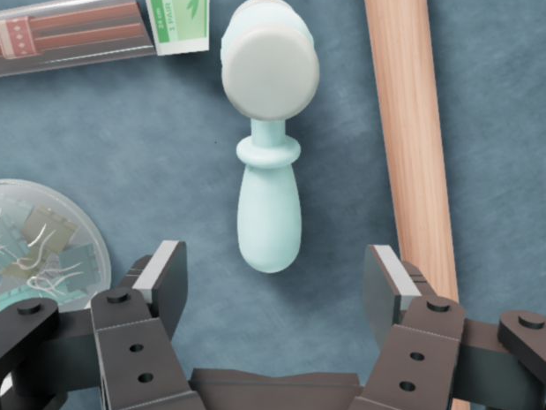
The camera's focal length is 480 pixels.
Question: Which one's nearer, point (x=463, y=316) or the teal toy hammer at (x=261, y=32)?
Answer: Point (x=463, y=316)

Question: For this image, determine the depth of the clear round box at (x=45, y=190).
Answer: Roughly 24.2 centimeters

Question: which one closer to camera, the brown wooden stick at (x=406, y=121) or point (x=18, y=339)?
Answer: Point (x=18, y=339)

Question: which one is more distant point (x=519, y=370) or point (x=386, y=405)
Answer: Point (x=519, y=370)

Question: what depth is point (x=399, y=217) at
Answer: Roughly 23.4 centimeters

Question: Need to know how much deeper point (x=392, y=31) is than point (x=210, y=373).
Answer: Roughly 11.3 centimeters

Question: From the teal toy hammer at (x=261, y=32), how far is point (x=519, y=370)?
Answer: Roughly 11.9 centimeters

